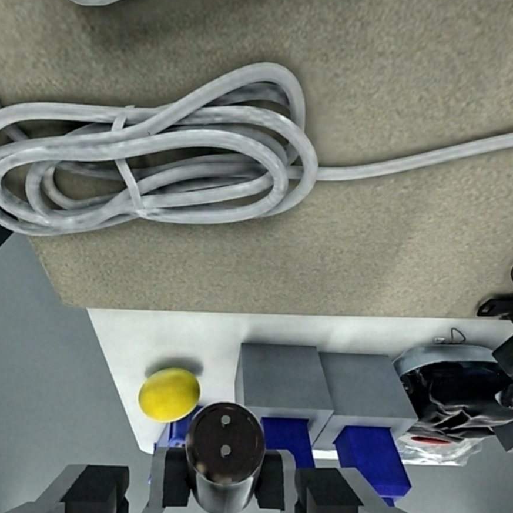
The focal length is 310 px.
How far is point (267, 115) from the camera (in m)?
0.151
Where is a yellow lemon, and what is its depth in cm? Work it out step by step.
Position in the image: (166, 398)
Opposite edges: (142, 410), (196, 379)
Apparent span = √((196 - 142)² + (410 - 379)²) = 62 px
True span ≈ 7.6 cm
Depth = focal length · true span / apparent span = 310 · 7.6 / 62 = 38.0 cm
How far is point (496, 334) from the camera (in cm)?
35.1
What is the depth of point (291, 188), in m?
0.200
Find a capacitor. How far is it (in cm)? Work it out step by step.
Position in the image: (232, 483)
Opposite edges: (187, 459), (263, 459)
Apparent span = 263 - 187 = 76 px
True span ≈ 2.5 cm
Depth = focal length · true span / apparent span = 310 · 2.5 / 76 = 10.2 cm
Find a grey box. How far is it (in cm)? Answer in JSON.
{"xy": [291, 389], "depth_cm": 32.5}
